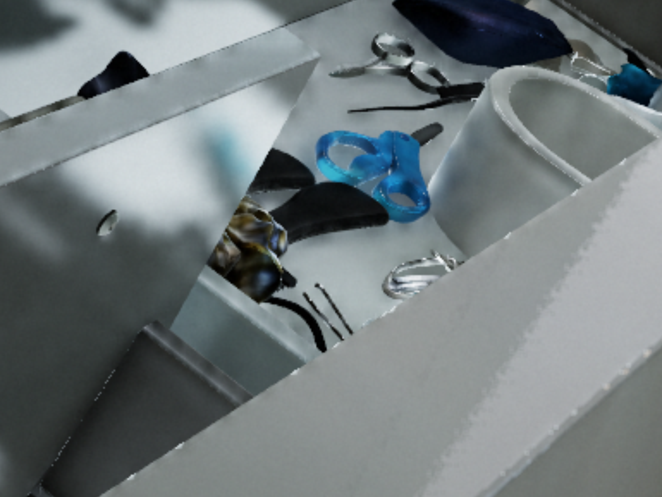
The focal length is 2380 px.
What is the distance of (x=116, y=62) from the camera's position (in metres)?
1.105

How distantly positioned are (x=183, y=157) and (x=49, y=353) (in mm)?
82

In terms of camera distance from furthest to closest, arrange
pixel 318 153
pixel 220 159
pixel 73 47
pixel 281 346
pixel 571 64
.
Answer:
pixel 571 64 → pixel 318 153 → pixel 73 47 → pixel 281 346 → pixel 220 159

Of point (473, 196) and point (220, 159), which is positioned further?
point (473, 196)

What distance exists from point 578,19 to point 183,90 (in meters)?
0.795

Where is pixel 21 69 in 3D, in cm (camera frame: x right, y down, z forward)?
(-13.8, -8.0, 106.0)

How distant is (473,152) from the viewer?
119.3cm

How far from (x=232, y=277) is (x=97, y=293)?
205 mm

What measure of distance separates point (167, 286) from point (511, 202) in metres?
0.341

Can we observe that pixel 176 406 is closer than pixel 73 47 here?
Yes

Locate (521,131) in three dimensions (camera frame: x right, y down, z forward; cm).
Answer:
(9.4, -5.8, 117.2)

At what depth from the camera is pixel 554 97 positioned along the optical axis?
49.31 inches

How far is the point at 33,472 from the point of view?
87.9cm

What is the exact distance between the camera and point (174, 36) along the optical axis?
1.191 meters

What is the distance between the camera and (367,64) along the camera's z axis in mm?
1329

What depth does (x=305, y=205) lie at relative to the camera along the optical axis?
114.1cm

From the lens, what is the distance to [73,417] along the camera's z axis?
87.6 centimetres
